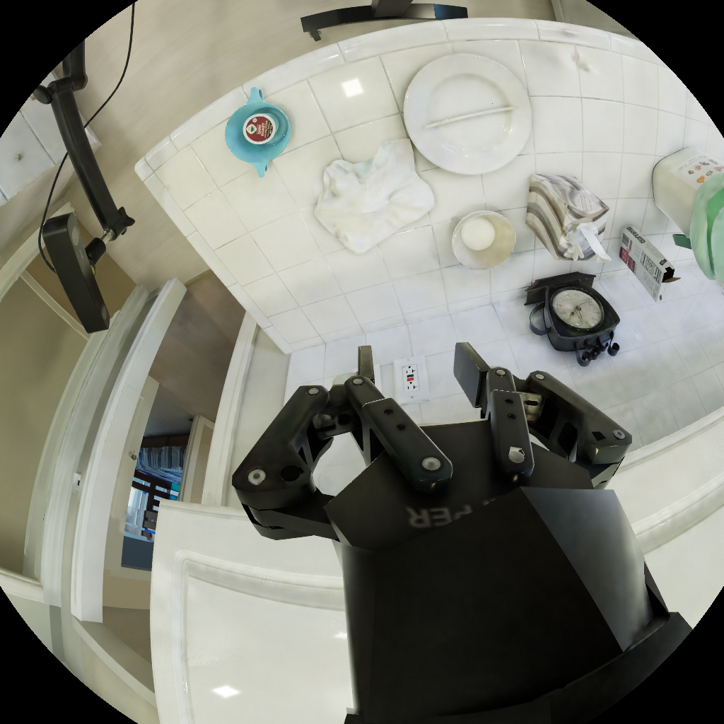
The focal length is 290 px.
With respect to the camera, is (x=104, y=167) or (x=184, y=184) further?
(x=104, y=167)

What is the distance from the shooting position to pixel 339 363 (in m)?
0.730

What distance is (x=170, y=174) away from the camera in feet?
1.234

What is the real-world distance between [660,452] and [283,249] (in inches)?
25.46

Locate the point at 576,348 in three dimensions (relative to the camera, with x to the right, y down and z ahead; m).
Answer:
(0.446, -0.029, 0.496)

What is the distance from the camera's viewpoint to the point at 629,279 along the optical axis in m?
0.554

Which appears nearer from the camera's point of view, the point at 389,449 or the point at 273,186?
the point at 389,449

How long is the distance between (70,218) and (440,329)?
0.710 metres

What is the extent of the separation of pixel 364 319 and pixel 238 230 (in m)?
0.363

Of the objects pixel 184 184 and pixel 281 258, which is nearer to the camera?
pixel 184 184

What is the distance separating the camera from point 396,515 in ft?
0.215

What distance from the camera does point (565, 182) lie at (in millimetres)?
367

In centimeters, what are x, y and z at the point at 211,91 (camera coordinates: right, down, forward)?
(-66.2, -119.1, 77.3)

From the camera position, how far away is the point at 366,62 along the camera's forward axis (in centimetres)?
26.4

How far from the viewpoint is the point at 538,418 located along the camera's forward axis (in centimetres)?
12.1

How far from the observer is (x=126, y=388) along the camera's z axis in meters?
1.161

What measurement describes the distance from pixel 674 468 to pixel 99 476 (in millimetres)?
1697
